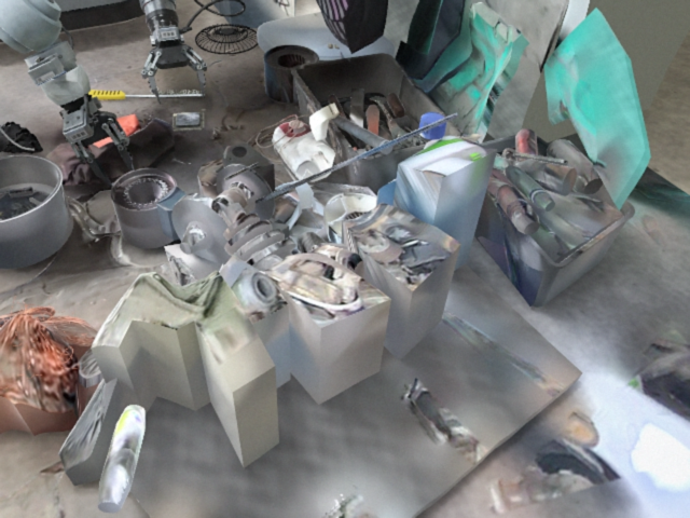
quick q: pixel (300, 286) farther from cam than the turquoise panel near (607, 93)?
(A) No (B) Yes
(A) No
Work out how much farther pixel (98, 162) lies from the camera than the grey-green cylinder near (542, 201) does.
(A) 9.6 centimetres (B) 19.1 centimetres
(B) 19.1 centimetres
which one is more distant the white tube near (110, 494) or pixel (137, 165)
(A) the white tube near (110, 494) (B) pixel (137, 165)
(B) pixel (137, 165)
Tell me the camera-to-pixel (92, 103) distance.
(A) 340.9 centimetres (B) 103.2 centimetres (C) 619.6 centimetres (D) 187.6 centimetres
(B) 103.2 centimetres
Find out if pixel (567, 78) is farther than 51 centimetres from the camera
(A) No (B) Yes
(B) Yes
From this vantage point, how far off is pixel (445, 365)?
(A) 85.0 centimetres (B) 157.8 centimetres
(A) 85.0 centimetres
